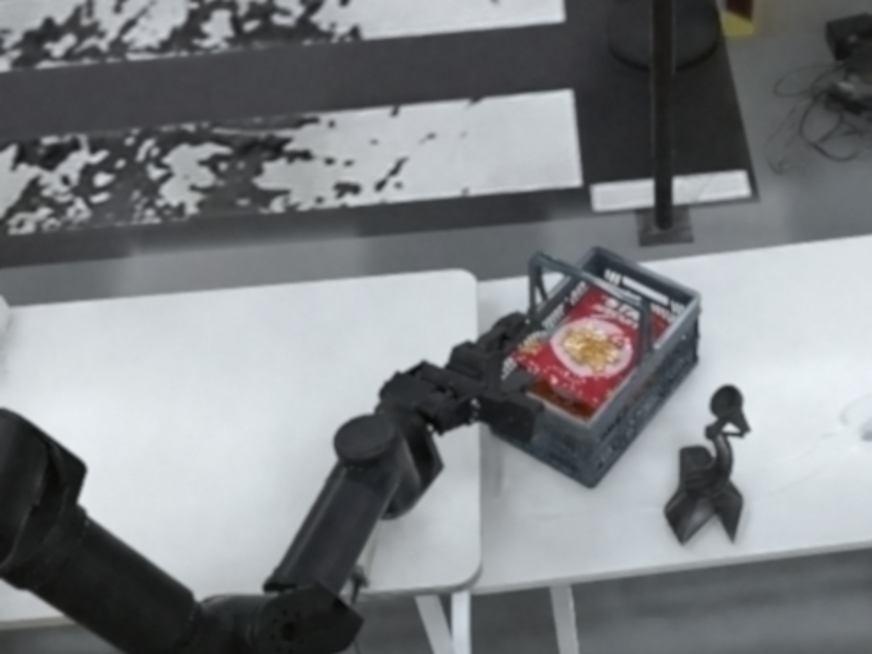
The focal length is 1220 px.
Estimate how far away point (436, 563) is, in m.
1.703
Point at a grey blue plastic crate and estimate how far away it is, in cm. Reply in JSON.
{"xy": [561, 450], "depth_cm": 178.6}
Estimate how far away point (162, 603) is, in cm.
114.2
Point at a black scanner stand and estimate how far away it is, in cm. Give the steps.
Position in the image: (696, 464)
Opposite edges: (697, 532), (734, 384)
Size in pixels = √((734 - 697)² + (532 - 384)²) = 153 px
Physical size ≈ 22.0 cm
Depth = focal length × physical size / size in pixels = 1220 × 22.0 / 153 = 175.4 cm
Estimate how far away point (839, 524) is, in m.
1.747
